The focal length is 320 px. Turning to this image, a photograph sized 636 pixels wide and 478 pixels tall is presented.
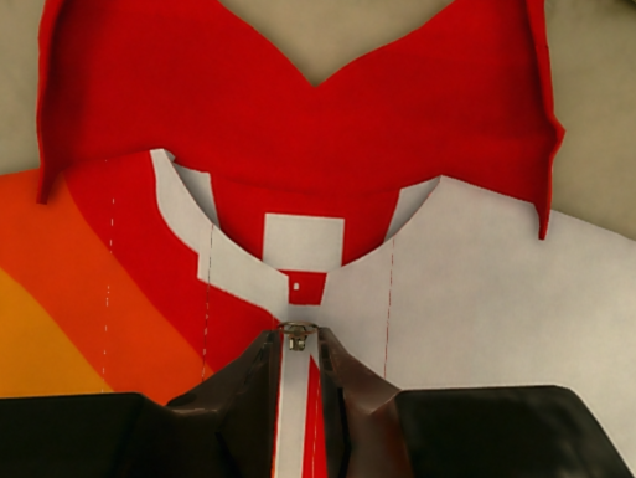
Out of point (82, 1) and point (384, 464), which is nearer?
point (384, 464)

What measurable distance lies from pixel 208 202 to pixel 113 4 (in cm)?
10.1

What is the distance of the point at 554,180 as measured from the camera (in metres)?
0.19

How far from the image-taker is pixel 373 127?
16.8cm

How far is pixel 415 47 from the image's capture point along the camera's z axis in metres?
0.18

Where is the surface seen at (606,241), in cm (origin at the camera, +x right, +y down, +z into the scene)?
(15.5, 0.2, 17.9)

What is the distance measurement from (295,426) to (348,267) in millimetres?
88

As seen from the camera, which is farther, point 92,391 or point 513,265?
point 513,265

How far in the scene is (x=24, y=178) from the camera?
15.1cm

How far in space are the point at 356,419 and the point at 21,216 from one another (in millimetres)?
177

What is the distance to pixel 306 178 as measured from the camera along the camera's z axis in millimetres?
167

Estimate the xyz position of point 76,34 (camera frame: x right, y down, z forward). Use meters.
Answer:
(-0.113, -0.094, 0.151)

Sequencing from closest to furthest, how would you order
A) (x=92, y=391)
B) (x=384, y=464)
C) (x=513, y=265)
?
(x=384, y=464) → (x=92, y=391) → (x=513, y=265)

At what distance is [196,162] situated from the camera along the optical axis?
0.526 ft

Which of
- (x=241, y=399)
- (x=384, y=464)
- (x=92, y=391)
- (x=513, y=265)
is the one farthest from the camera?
(x=513, y=265)

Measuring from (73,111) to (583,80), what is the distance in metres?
0.28

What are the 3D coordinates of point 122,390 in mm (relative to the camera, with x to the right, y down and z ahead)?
(-95, 73, 151)

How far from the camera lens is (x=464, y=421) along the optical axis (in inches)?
1.28

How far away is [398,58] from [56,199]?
18.4cm

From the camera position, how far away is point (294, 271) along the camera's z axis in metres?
0.17

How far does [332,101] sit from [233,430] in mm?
147

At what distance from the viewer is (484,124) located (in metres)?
0.18
